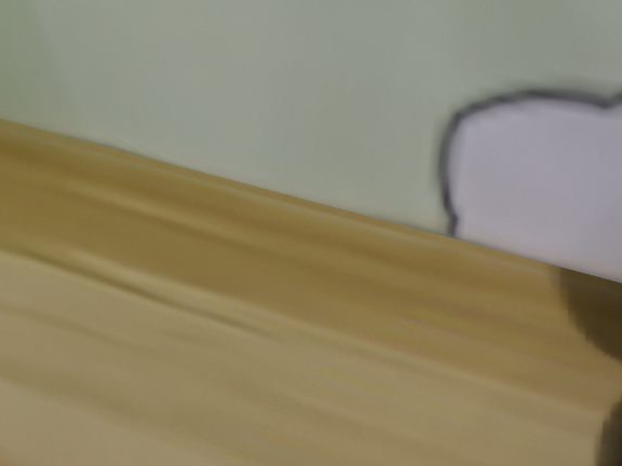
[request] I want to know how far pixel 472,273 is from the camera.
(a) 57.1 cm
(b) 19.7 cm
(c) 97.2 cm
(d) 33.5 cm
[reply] d
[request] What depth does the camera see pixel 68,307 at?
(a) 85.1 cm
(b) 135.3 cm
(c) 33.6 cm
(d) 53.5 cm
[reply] c
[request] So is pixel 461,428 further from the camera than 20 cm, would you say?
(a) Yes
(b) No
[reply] a
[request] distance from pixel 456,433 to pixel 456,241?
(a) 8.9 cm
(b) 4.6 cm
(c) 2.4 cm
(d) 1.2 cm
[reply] a
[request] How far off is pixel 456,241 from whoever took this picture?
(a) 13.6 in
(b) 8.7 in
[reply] a
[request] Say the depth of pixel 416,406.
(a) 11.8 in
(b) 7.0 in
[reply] a
